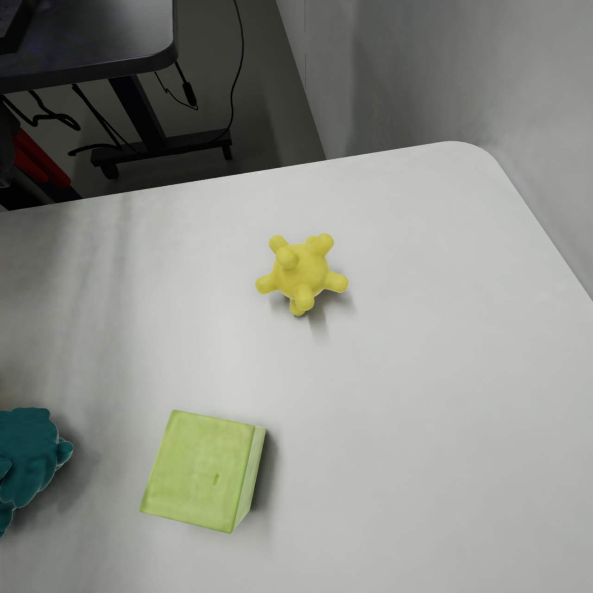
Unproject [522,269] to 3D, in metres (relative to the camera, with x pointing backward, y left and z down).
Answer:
(-0.279, -0.214, -0.025)

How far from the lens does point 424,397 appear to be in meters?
0.233

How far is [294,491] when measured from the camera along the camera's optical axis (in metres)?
0.209

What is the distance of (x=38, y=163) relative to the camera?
0.370 m

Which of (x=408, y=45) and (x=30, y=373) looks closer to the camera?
(x=30, y=373)

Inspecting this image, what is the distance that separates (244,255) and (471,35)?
1.241 feet

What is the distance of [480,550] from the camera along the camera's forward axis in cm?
19.1

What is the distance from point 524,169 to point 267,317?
0.311 m

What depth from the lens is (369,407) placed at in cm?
23.1

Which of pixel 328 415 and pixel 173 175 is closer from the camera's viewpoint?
pixel 328 415

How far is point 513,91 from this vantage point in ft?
1.011

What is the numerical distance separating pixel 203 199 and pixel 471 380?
31.7cm

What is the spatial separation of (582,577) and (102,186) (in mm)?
1542

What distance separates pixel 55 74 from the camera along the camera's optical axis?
26.7cm

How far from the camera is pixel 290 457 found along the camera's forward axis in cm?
21.8

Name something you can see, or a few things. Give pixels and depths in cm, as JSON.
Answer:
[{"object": "light green block", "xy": [193, 445], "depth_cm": 17.6}, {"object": "yellow spiky toy", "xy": [298, 261], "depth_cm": 22.5}]

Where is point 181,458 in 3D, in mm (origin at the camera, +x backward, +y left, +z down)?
(-173, 67, 95)

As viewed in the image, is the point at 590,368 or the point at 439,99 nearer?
the point at 590,368
